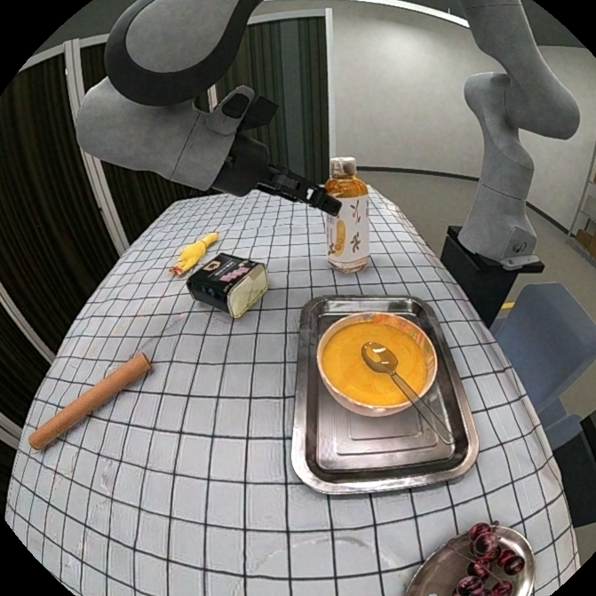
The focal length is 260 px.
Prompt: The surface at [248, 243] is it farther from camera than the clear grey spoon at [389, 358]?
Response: yes

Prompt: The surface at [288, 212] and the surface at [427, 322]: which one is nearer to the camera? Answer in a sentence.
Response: The surface at [427, 322] is closer.

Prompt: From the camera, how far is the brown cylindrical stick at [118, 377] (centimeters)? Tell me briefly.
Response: Depth: 26.4 centimeters.

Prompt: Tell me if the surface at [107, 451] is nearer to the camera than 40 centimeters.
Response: yes

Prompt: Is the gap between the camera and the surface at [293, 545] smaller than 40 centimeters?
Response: yes

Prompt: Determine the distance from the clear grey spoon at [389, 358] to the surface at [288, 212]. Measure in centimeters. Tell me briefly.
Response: Around 51.4 centimeters.

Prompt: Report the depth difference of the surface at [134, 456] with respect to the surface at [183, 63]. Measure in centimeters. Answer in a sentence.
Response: The surface at [134, 456] sits 10.3 centimeters further back.

